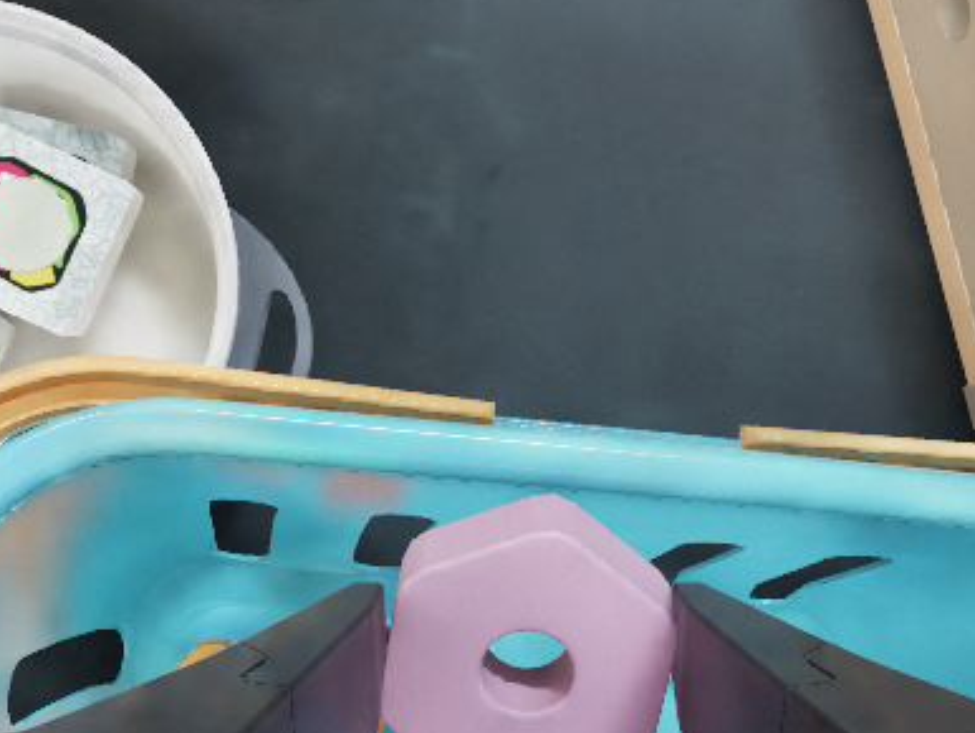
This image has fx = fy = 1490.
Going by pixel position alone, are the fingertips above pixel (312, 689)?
yes
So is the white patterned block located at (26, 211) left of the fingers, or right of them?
left
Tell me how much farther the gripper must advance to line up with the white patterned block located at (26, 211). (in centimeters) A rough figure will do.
14
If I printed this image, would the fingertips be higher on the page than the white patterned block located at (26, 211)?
no
